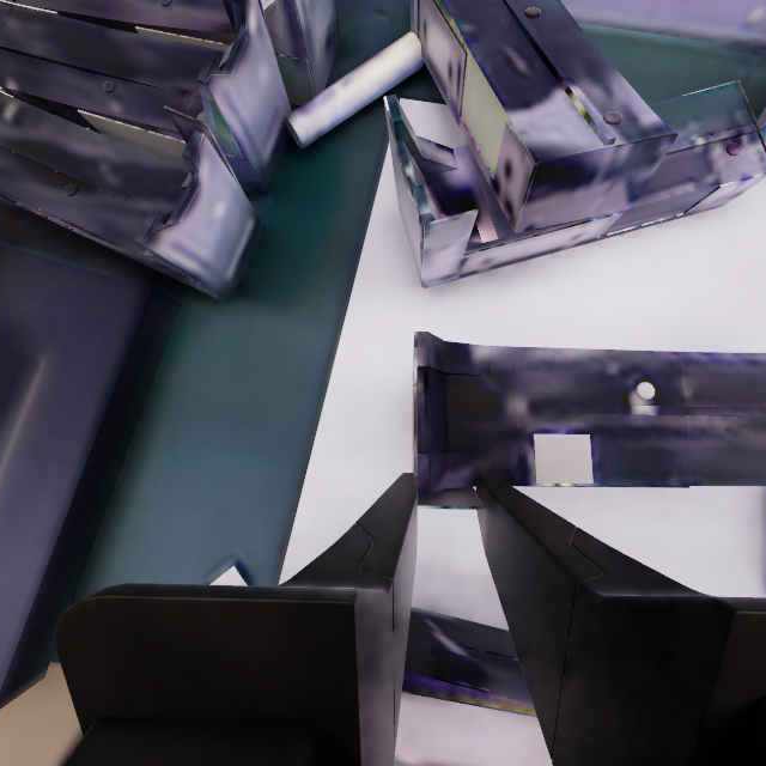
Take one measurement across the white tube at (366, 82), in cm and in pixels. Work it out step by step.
Real span ≈ 7.9 cm
Edge pixels: (292, 133), (421, 45)
Span in the image = √((421 − 292)² + (133 − 45)²) = 156 px
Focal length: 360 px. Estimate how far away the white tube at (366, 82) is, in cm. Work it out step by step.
Distance = focal length × real span ÷ span in the image = 360 × 7.9 ÷ 156 = 18.2 cm
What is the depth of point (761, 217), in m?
0.175
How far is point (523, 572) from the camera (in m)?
0.070
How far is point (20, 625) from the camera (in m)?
0.149
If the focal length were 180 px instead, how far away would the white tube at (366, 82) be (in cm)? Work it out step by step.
Distance = focal length × real span ÷ span in the image = 180 × 7.9 ÷ 156 = 9.1 cm
